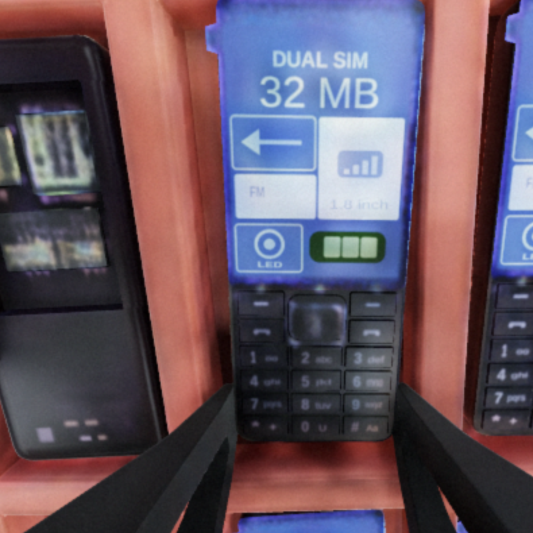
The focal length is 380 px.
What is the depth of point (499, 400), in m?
0.108
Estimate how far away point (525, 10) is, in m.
0.084
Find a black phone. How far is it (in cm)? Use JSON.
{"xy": [350, 190], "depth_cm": 9.5}
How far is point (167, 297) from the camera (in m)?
0.100
